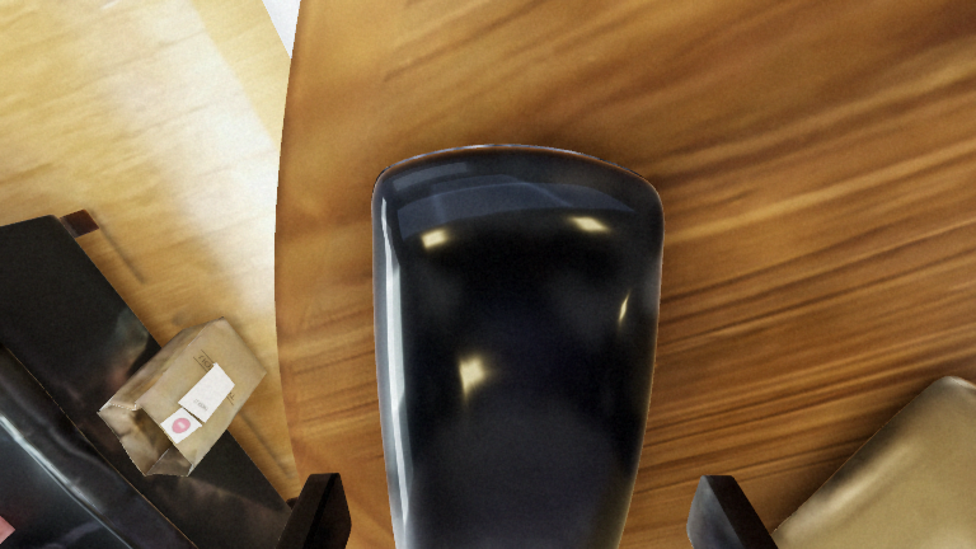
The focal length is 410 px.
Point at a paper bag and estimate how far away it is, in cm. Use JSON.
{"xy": [170, 430], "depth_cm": 93.3}
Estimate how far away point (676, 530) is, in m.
0.148
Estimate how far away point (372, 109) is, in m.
0.090
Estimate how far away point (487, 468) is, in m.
0.091
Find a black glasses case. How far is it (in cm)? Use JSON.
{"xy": [526, 270], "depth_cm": 7.4}
